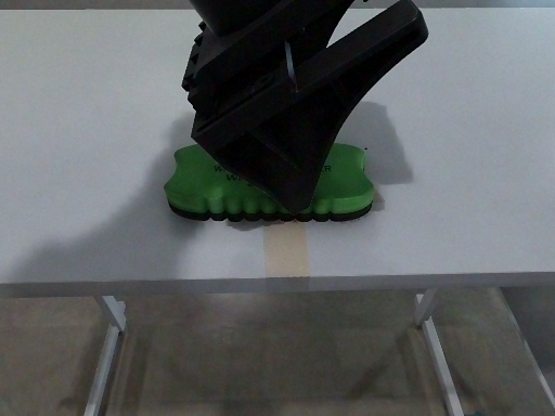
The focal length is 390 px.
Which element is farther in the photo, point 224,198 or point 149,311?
point 149,311

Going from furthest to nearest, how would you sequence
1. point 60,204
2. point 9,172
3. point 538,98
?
point 538,98, point 9,172, point 60,204

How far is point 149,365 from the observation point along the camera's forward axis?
0.914 meters

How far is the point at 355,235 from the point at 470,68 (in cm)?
25.3

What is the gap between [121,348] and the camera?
94.3cm

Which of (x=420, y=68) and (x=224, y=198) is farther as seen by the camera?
(x=420, y=68)

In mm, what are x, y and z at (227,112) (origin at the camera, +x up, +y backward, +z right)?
(40, -163, -21)

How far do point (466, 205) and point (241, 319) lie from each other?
0.829m

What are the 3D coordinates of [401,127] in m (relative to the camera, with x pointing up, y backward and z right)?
(0.064, -0.309, 0.099)

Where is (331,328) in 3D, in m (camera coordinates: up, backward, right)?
(-0.304, -0.980, 0.135)

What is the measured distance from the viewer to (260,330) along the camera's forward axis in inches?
38.40

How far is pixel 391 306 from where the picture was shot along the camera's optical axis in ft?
3.365

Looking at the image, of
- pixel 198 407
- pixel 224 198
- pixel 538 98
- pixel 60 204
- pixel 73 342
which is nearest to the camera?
pixel 224 198

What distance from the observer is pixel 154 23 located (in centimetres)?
44.9

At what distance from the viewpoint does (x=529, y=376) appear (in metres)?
0.902

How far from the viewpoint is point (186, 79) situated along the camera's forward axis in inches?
6.46

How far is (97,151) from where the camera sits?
0.286m

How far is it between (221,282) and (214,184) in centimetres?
5.9

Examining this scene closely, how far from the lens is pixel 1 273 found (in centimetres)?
21.2

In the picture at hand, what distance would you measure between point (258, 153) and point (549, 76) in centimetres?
33.3

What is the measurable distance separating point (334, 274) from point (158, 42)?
0.332m

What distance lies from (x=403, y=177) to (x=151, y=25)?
0.346 meters

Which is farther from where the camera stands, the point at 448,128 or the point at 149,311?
the point at 149,311
